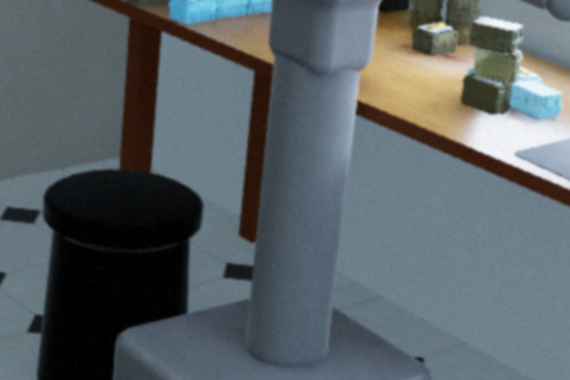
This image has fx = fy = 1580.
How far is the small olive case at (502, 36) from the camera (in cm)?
322.2
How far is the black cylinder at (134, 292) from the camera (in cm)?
345.8
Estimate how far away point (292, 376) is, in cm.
317.0
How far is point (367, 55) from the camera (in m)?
3.026
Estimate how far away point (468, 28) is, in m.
3.697
